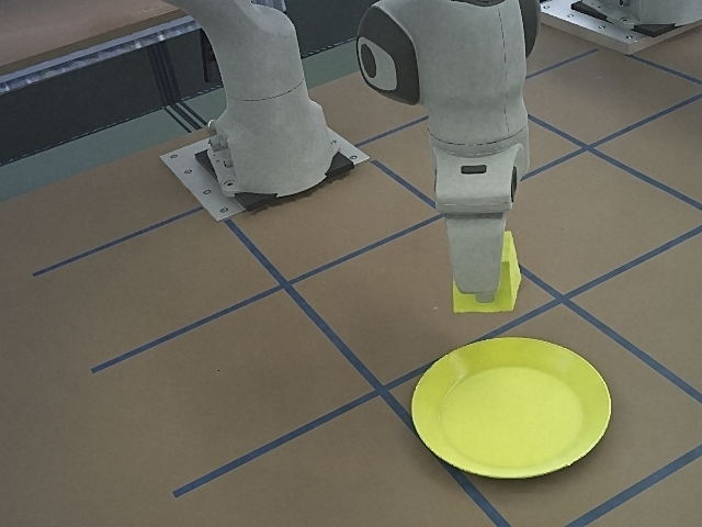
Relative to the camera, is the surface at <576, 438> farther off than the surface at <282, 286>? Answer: No.
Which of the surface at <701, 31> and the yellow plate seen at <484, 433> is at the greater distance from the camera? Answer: surface at <701, 31>
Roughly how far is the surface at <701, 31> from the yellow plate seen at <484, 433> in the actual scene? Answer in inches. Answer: 38.9
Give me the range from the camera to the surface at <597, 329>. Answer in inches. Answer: 37.8
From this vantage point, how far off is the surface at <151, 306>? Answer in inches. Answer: 44.0
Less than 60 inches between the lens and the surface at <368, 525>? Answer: Yes.
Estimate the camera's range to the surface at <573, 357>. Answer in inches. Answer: 35.6
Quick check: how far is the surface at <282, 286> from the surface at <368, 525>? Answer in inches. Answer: 15.2
